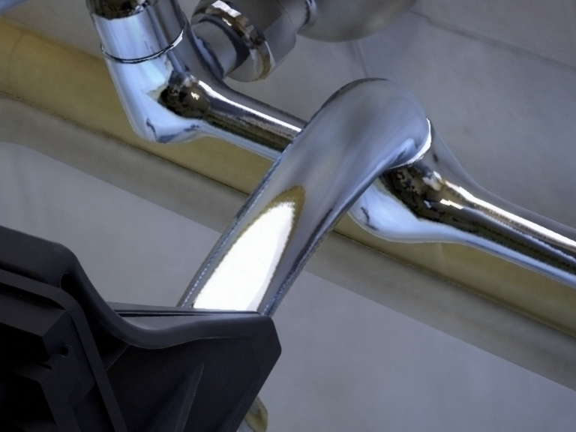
Query: Camera-to-faucet spout at (391, 124) range? No need to be exact.
Result: About 67 centimetres.
Query: Camera-to-pixel (392, 16) range? No need to be exact.
Result: About 81 centimetres.
Query: Camera-to-pixel (365, 100) range? No need to be exact.
Result: About 67 centimetres.
Query: Camera-to-pixel (506, 389) range? No need to be exact.
Result: About 88 centimetres.
